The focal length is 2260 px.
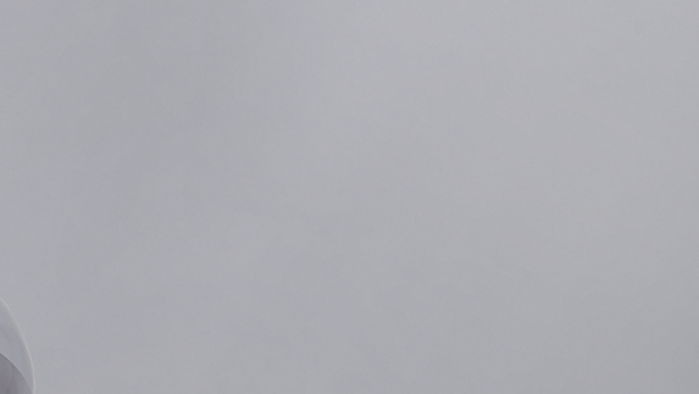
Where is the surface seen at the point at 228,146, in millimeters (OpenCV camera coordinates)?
(-46, -19, 864)

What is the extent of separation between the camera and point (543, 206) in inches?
34.01

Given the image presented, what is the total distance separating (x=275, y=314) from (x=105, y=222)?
0.074 m

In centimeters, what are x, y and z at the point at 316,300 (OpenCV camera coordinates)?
(-1.2, 3.7, 80.7)

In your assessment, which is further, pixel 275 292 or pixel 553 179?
pixel 553 179

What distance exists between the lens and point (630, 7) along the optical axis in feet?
3.179

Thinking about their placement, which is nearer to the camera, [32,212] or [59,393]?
[59,393]

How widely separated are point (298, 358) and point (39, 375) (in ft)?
0.297

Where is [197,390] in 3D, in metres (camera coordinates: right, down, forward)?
(-0.052, 0.066, 0.766)

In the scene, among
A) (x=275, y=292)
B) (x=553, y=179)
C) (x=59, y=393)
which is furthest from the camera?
(x=553, y=179)

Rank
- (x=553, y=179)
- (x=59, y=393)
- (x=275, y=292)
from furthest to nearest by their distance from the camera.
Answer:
(x=553, y=179), (x=275, y=292), (x=59, y=393)

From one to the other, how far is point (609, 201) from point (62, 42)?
224 mm

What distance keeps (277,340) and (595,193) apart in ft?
0.511

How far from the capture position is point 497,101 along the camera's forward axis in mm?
908

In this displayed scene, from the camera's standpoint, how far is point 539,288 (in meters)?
0.829

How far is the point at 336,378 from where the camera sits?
780 mm

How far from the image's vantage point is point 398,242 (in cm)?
83.7

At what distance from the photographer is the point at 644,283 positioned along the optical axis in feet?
2.753

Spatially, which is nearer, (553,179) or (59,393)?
(59,393)

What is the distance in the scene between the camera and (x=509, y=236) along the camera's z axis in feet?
2.783

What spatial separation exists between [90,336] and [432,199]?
152 millimetres

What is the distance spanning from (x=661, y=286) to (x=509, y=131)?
96 millimetres

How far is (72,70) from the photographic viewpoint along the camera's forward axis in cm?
88.5
